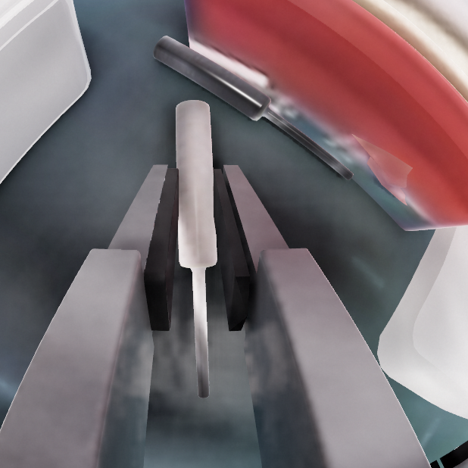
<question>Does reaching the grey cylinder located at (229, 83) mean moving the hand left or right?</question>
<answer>right</answer>
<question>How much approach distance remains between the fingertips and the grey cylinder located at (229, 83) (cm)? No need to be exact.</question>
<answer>3</answer>
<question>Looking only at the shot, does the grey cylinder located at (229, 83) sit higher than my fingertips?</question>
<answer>yes</answer>
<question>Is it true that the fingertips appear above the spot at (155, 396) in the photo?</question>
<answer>yes</answer>
